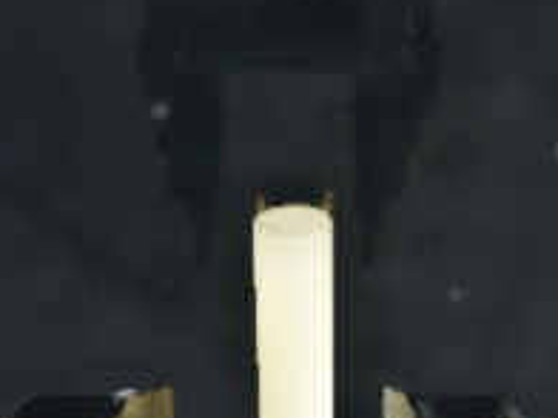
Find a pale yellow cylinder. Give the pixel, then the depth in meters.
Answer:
[294, 282], 0.162 meters

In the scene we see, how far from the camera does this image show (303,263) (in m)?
0.16

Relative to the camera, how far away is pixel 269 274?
6.44 inches

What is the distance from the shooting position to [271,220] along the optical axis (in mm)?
166

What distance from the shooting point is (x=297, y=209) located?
170 mm
